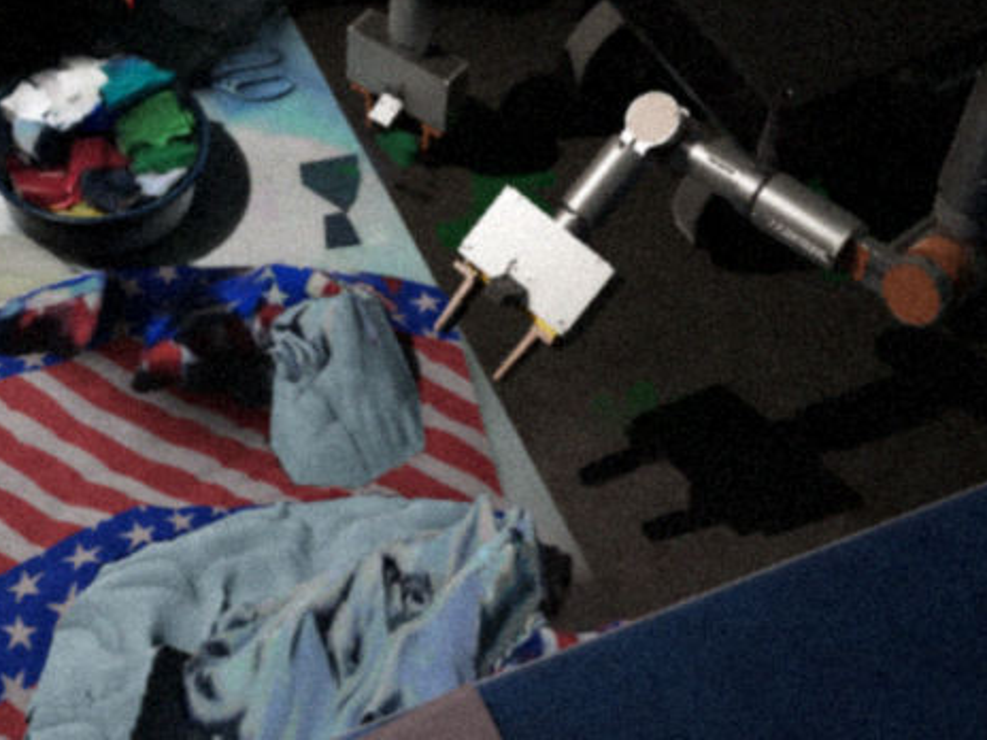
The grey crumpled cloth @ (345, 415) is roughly 16 cm across.
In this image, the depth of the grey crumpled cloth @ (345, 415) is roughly 176 cm.
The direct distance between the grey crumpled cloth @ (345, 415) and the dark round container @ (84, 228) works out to 37 cm.
